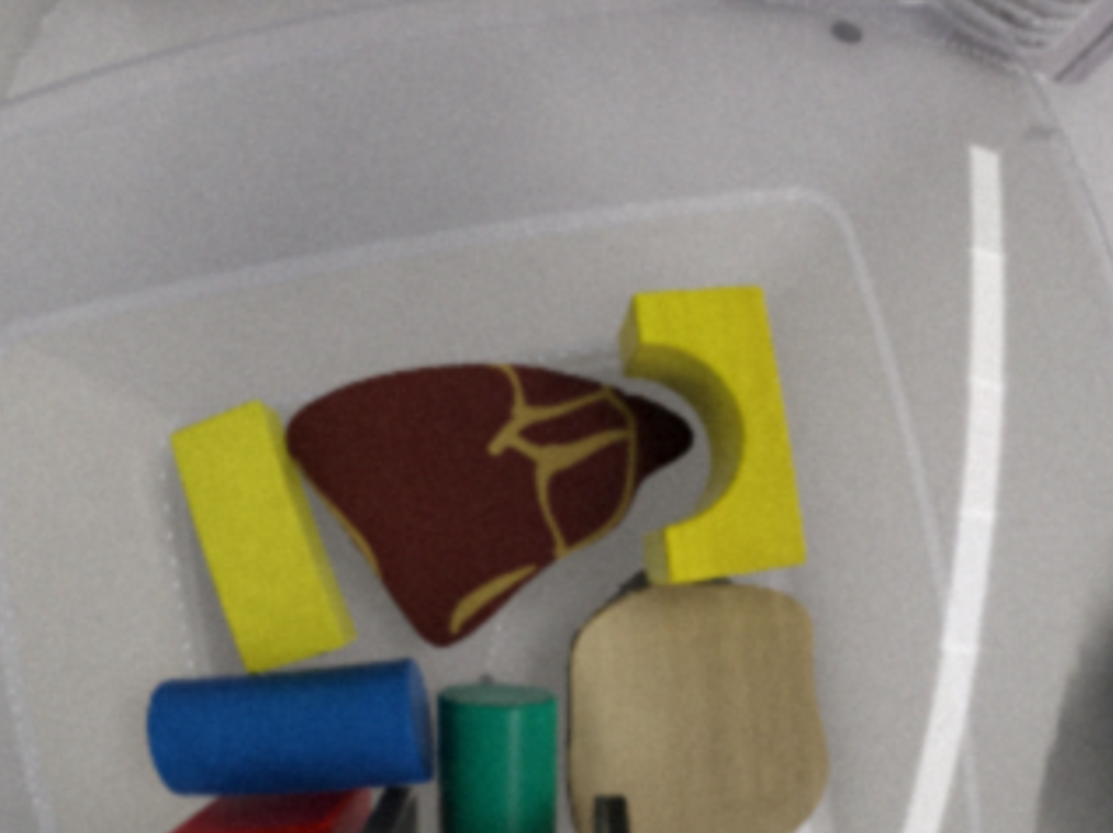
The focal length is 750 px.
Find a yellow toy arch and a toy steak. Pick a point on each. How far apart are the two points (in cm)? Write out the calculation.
Yellow toy arch: pixel (694, 330), depth ≈ 16.2 cm
Toy steak: pixel (509, 446), depth ≈ 17.6 cm
Difference in the image plane ≈ 4.9 cm
Depth difference = 17.6 - 16.2 = 1.4 cm
Distance = sqrt(difference in the image plane^2 + depth difference^2) = sqrt(4.9^2 + 1.4^2) = 5.1 cm
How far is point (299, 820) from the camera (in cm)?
12.6
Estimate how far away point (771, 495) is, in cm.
15.3
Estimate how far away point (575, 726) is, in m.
0.160
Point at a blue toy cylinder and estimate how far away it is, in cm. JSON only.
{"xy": [341, 726], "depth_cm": 13.8}
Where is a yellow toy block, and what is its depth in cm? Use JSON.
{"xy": [288, 554], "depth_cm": 15.8}
